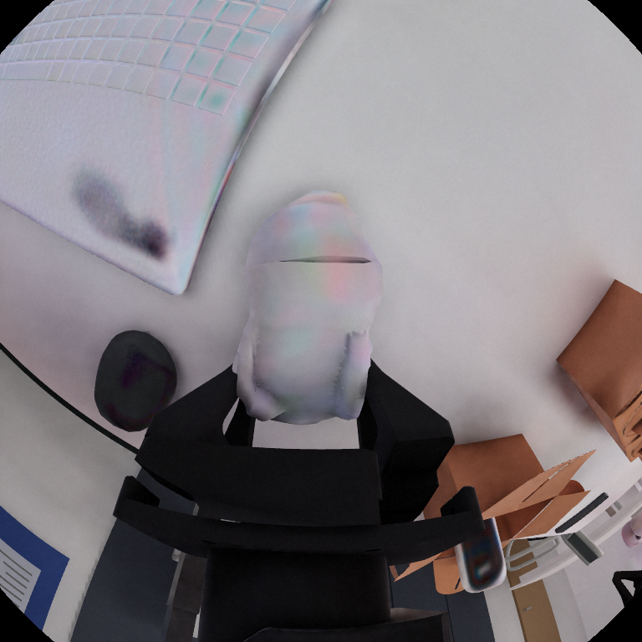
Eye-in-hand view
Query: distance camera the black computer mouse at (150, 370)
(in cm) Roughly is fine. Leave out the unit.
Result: 17
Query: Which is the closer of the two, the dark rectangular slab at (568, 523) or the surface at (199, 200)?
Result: surface at (199, 200)
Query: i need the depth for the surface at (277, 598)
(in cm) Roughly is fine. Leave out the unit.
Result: 4
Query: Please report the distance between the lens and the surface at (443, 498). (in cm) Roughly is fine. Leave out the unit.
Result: 21
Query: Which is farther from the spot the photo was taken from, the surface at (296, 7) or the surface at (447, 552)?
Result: surface at (447, 552)
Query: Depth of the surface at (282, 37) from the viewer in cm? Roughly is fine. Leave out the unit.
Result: 9
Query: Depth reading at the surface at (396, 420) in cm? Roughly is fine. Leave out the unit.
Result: 8
